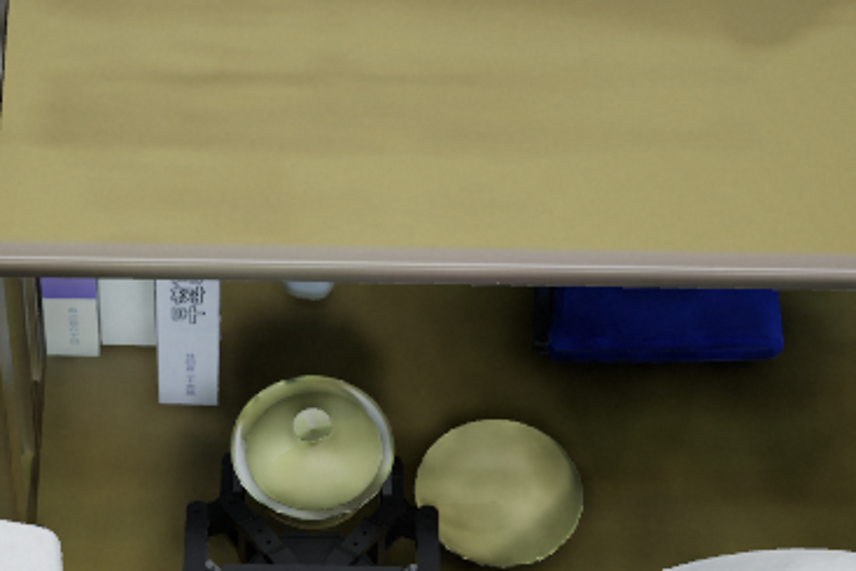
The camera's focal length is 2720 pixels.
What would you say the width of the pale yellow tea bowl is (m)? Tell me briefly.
0.09m
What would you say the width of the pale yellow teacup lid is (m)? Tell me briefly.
0.08m
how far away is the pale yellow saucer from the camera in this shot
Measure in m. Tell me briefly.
Looks like 1.58m.
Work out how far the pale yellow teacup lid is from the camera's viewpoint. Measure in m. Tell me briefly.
1.47m, roughly.
